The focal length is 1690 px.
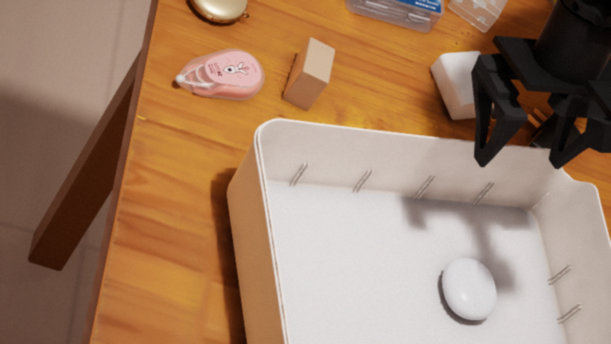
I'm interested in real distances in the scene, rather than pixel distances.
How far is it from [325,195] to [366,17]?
0.707ft

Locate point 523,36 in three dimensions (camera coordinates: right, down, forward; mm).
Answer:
(213, -132, 1651)

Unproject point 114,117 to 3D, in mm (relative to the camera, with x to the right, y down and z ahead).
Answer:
(-207, -59, 1830)

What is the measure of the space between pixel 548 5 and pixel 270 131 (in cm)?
44.5

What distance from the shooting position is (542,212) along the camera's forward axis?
151.6cm

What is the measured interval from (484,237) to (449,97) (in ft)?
0.462

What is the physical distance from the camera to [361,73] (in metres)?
1.538

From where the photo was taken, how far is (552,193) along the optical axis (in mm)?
1503

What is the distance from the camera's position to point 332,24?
1.555 meters

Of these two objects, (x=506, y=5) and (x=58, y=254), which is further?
(x=58, y=254)

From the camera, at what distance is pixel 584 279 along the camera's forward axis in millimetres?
1452

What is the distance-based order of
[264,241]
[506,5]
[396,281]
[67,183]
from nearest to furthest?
1. [264,241]
2. [396,281]
3. [506,5]
4. [67,183]

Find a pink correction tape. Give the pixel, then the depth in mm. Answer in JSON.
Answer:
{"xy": [231, 80], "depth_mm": 1448}

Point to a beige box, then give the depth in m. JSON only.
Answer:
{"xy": [309, 80], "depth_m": 1.454}

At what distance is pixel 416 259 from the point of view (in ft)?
4.747

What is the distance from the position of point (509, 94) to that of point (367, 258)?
0.199 meters

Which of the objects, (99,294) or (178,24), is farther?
(178,24)

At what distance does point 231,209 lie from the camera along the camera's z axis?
138.1cm

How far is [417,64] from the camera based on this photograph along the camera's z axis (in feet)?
5.159

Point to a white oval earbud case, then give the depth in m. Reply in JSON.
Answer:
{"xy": [468, 277], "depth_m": 1.427}
